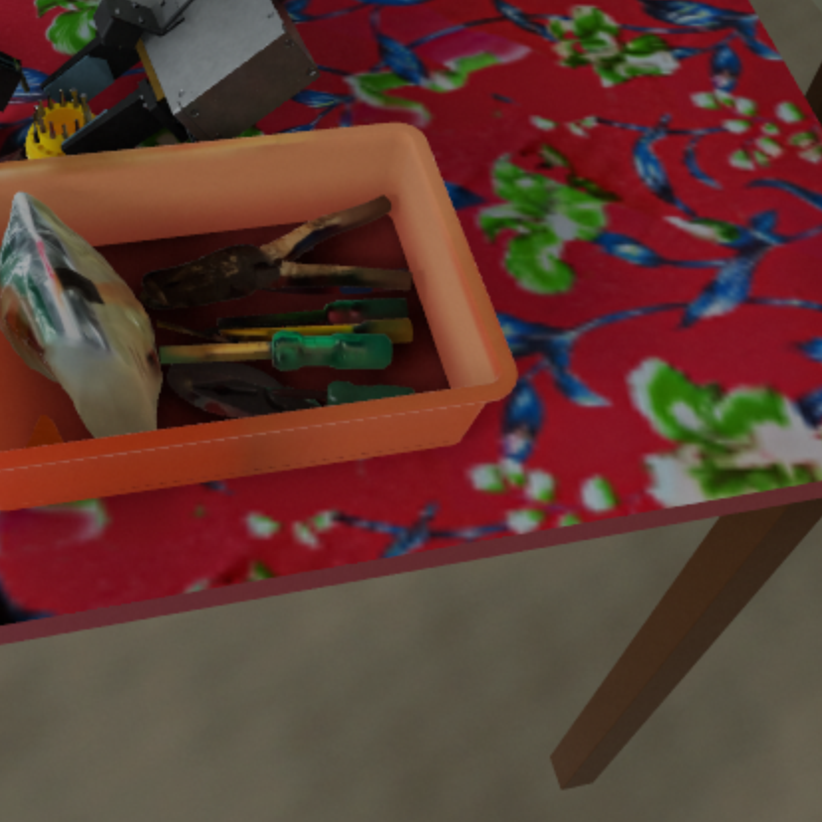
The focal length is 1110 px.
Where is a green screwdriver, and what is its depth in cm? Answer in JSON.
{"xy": [342, 310], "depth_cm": 64.0}
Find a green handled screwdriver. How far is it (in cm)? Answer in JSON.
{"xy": [296, 354], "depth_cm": 61.5}
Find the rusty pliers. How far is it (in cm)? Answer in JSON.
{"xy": [223, 267], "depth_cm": 65.0}
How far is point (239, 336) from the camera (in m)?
0.63
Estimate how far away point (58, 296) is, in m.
0.58
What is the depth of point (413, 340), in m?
0.65
